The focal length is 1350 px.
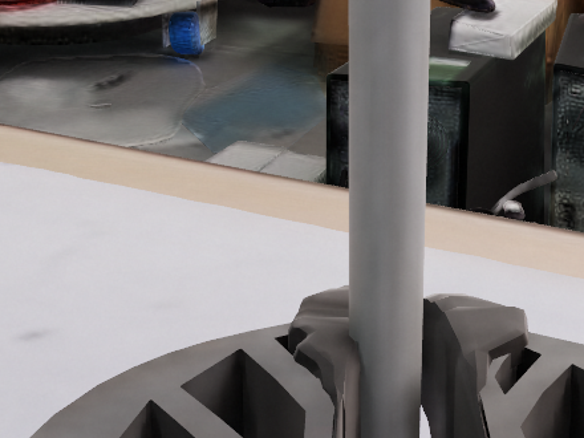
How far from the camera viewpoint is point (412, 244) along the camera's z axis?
9.6cm

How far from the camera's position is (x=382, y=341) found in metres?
0.099

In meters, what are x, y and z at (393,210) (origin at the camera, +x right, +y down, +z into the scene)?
(0.007, -0.001, 0.094)

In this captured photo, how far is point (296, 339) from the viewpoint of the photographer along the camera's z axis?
104 mm

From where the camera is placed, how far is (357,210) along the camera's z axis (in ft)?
0.313

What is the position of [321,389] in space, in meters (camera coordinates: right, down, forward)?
(0.002, 0.011, 0.090)

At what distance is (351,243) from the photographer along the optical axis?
0.098m

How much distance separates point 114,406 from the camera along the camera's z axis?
8.7cm

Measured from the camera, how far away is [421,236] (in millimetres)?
97

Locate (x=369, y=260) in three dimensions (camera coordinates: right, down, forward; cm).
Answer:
(0.6, 0.3, 9.6)

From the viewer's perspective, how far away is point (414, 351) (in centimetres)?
10.0

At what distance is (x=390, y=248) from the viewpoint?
3.76 inches
